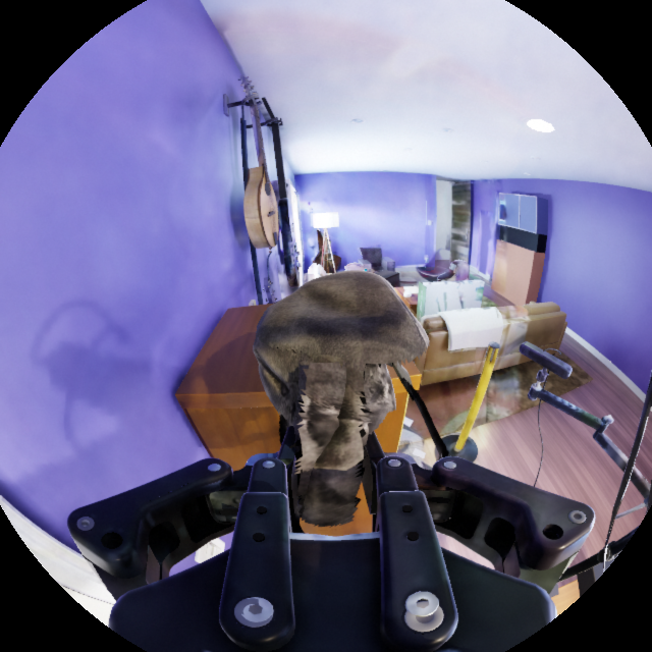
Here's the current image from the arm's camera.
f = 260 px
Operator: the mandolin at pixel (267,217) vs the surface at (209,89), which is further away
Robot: The mandolin at pixel (267,217)
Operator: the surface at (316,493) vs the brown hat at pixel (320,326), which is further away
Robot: The brown hat at pixel (320,326)
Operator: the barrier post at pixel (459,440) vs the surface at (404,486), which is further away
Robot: The barrier post at pixel (459,440)
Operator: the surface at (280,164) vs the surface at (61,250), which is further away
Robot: The surface at (280,164)
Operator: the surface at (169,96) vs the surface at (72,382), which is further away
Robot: The surface at (169,96)
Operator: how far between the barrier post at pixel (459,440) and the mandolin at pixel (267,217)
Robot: 193.0 centimetres
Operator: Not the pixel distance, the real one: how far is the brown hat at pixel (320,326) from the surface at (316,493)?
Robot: 7.3 centimetres
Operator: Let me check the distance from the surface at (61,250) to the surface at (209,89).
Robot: 72.3 centimetres
